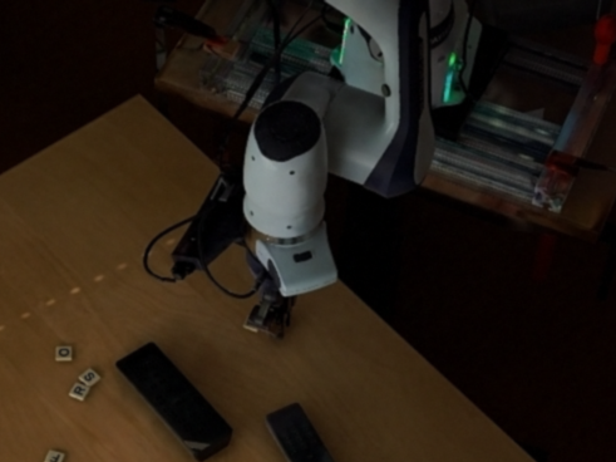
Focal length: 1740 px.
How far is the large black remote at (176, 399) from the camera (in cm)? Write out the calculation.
Actual span ≈ 5.6 cm
Endpoints: (158, 416), (193, 385)
Span in the image = √((193 − 158)² + (416 − 385)²) = 47 px
Distance from the camera = focal length × actual span ÷ span in the image = 1740 × 5.6 ÷ 47 = 207.3 cm
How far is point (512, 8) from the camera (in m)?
2.35
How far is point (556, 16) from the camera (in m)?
2.38
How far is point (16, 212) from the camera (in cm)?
215.9
